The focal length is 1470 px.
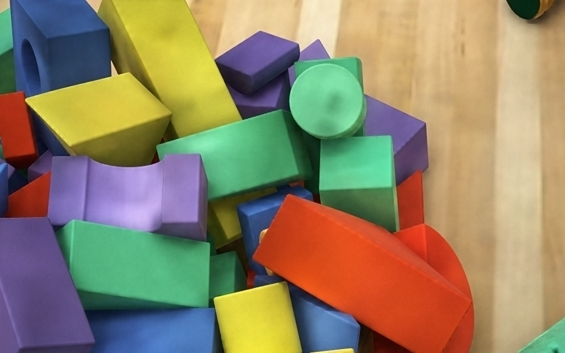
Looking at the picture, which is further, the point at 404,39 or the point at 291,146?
the point at 404,39

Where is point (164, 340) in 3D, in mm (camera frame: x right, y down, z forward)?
(-58, 80, 717)

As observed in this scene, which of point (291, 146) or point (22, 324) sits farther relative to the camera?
point (291, 146)

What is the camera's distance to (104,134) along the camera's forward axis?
737mm

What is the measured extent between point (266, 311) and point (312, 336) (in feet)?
0.10

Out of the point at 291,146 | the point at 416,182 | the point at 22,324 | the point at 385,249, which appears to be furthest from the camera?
the point at 416,182

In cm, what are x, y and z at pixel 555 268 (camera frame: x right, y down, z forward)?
(15.1, 5.1, 81.1)

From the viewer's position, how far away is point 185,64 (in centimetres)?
78.3

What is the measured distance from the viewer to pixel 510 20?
3.143ft

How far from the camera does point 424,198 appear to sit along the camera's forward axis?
858mm

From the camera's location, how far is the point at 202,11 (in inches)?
39.35

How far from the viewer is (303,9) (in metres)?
0.99

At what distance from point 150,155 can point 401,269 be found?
0.16 m

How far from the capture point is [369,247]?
0.71 m

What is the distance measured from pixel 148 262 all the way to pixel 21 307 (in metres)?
0.08

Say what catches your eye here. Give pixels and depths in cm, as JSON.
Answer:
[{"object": "purple block", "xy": [178, 179], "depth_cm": 72.5}, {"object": "yellow triangular block", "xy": [133, 124], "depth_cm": 75.3}, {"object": "green block", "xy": [332, 99], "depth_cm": 74.2}, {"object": "red block", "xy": [314, 251], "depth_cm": 71.1}]

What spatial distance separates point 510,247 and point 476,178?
57 millimetres

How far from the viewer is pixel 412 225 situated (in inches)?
32.27
